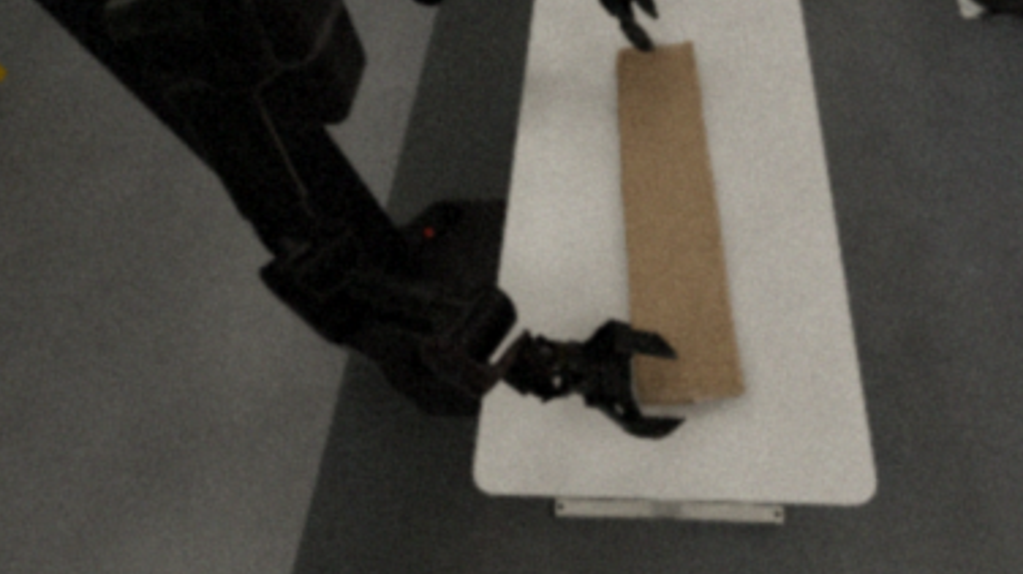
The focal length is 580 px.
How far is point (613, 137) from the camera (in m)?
1.176
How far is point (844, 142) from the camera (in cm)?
207.6
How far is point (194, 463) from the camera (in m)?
1.828
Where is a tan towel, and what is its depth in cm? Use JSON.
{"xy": [670, 115], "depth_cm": 116.5}
